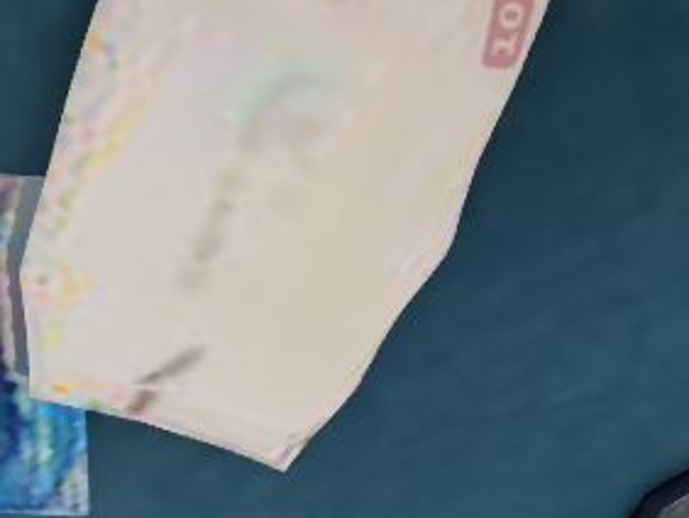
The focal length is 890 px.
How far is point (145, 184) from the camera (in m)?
0.21
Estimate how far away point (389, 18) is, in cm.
19.3
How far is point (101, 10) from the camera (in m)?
0.20
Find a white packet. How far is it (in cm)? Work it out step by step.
Pixel: (294, 96)
Edge pixels: (78, 64), (466, 193)
Size in the image = sqrt((466 - 78)**2 + (193 - 64)**2) = 409 px
True size ~ 9.9 cm
Depth = focal length * true size / size in the image = 890 * 9.9 / 409 = 21.5 cm
